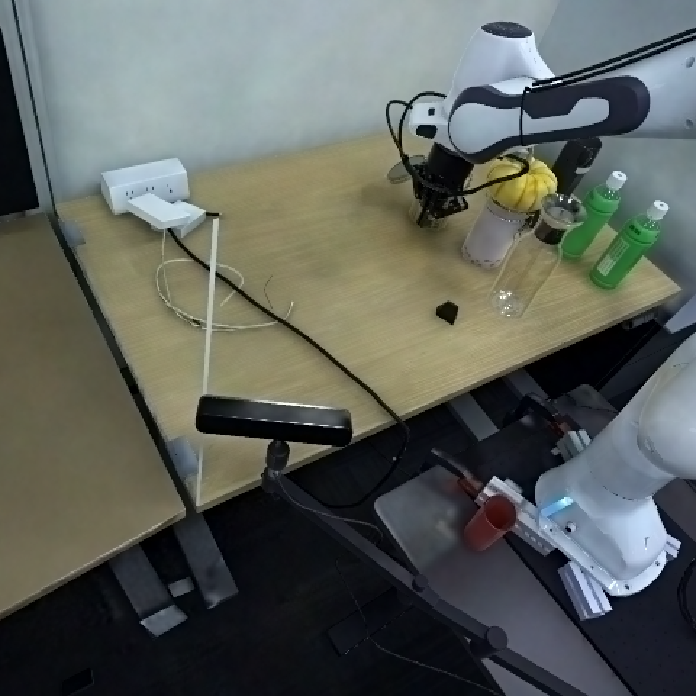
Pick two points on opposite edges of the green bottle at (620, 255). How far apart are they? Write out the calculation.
True span ≈ 18.0 cm
Edge pixels: (596, 285), (652, 217)
Apparent span = √((652 − 596)² + (285 − 217)²) = 88 px
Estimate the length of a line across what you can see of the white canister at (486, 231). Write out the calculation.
True span ≈ 8.7 cm
Edge pixels: (472, 225), (511, 242)
Apparent span = √((511 − 472)² + (242 − 225)²) = 43 px
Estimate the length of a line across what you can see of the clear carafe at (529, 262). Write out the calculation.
True span ≈ 8.6 cm
Edge pixels: (510, 250), (551, 275)
Apparent span = √((551 − 510)² + (275 − 250)²) = 48 px
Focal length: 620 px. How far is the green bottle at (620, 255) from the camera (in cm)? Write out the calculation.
Distance from the camera = focal length × true span ÷ apparent span = 620 × 18.0 ÷ 88 = 126.8 cm
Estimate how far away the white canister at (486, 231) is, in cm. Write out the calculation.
Distance from the camera = focal length × true span ÷ apparent span = 620 × 8.7 ÷ 43 = 125.4 cm
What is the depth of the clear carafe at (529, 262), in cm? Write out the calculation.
Distance from the camera = focal length × true span ÷ apparent span = 620 × 8.6 ÷ 48 = 111.1 cm
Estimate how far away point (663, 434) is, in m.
0.73
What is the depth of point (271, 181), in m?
1.43
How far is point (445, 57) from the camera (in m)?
1.57
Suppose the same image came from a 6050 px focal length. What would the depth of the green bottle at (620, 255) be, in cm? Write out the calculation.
Distance from the camera = focal length × true span ÷ apparent span = 6050 × 18.0 ÷ 88 = 1237.5 cm
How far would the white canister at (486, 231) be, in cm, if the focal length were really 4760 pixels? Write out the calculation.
Distance from the camera = focal length × true span ÷ apparent span = 4760 × 8.7 ÷ 43 = 963.1 cm
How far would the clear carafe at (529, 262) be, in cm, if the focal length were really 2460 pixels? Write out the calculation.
Distance from the camera = focal length × true span ÷ apparent span = 2460 × 8.6 ÷ 48 = 440.8 cm
